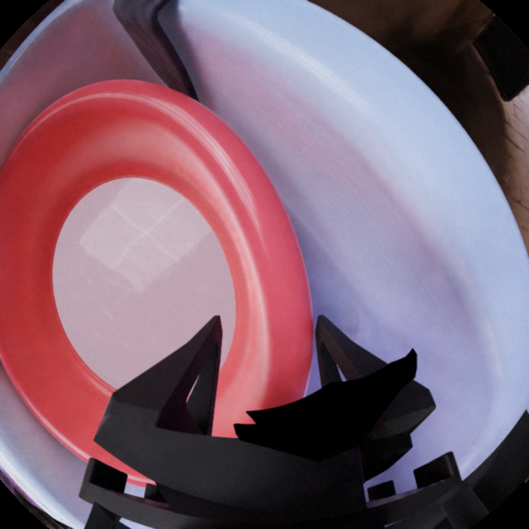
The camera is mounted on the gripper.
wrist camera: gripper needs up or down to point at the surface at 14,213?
Up

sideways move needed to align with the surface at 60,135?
Left by 182 mm

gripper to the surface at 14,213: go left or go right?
Left

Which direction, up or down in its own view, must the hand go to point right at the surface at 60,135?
Up

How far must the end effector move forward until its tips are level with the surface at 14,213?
Approx. 68 mm

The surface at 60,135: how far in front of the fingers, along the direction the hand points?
Approx. 76 mm

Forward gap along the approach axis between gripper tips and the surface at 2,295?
Approx. 22 mm

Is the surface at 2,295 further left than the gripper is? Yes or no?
Yes

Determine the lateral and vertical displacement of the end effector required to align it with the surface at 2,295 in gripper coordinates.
Left by 324 mm, down by 19 mm

